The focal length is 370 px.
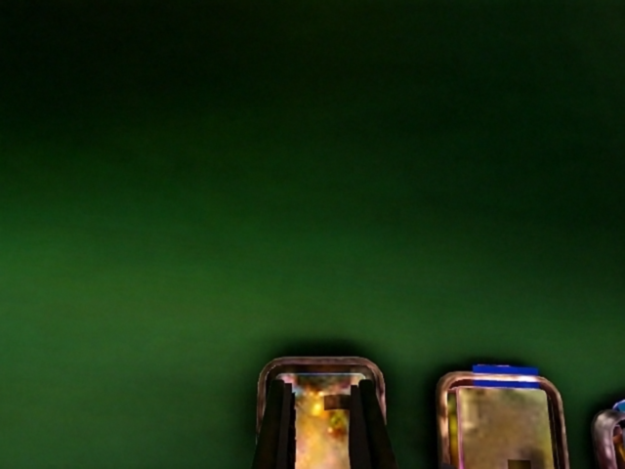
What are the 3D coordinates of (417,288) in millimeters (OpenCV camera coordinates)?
(39, 20, 138)

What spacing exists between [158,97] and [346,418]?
0.145 metres

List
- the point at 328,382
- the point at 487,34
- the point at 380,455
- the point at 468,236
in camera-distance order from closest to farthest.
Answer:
the point at 380,455 → the point at 328,382 → the point at 468,236 → the point at 487,34

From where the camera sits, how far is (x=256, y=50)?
0.161m

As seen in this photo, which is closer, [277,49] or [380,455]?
[380,455]

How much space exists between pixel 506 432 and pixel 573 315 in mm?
51

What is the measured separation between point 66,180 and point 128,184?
2.5 cm

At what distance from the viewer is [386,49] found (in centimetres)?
16.1

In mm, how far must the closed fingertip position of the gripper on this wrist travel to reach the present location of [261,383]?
21

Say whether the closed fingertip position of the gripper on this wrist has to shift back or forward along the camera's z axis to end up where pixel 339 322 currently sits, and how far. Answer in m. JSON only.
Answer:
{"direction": "forward", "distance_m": 0.023}

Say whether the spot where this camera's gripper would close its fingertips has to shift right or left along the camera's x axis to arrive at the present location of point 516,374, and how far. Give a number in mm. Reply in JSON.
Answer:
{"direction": "right", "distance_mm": 66}

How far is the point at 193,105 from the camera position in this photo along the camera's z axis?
0.509 ft

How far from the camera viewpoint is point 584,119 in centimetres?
15.3

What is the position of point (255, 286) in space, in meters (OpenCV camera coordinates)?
(-0.021, 0.020, 0.138)

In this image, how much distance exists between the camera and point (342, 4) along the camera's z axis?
0.546 ft

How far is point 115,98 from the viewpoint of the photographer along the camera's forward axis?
156mm

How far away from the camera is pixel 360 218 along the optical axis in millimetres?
144

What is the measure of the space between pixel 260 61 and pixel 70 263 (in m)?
0.113

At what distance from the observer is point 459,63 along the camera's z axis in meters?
0.159

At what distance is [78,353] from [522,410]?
0.154 m

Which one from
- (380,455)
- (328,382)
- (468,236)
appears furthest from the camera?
(468,236)

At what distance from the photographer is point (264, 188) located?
0.482 feet

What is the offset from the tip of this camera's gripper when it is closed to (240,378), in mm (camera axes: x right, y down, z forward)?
(-28, -4, 19)

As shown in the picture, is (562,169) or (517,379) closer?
(517,379)

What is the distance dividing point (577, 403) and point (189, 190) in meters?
0.162

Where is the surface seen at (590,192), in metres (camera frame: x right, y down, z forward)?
(0.110, -0.016, 0.146)

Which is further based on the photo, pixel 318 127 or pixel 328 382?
pixel 318 127
